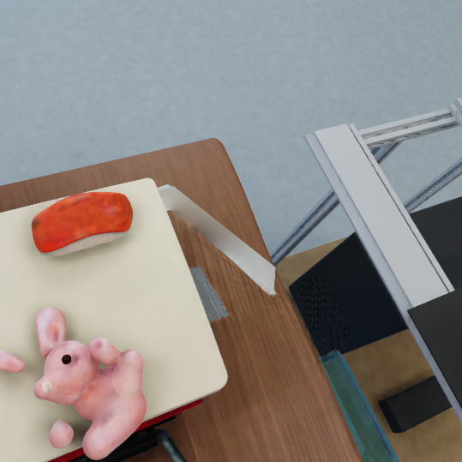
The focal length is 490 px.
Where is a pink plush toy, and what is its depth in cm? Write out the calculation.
Pixel: (122, 409)
Edge pixels: (37, 315), (135, 430)
Apparent size = √((135 − 37)² + (430 − 315)²) = 151 px
True size ≈ 8.4 cm
Distance from the camera = focal length × true size ÷ apparent size = 490 × 8.4 ÷ 151 = 27.3 cm
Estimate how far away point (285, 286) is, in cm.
103.5
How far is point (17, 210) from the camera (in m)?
0.327
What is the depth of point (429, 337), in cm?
43.8
